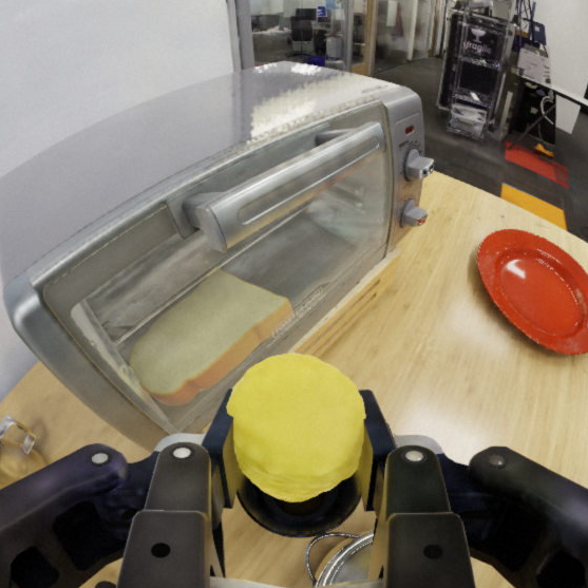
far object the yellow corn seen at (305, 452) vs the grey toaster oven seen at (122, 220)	grey toaster oven
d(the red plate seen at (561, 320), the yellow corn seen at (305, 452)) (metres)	0.503
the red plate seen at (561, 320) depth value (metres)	0.379
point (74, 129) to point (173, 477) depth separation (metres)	0.258
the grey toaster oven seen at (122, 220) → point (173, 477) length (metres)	0.124
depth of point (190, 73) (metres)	0.421
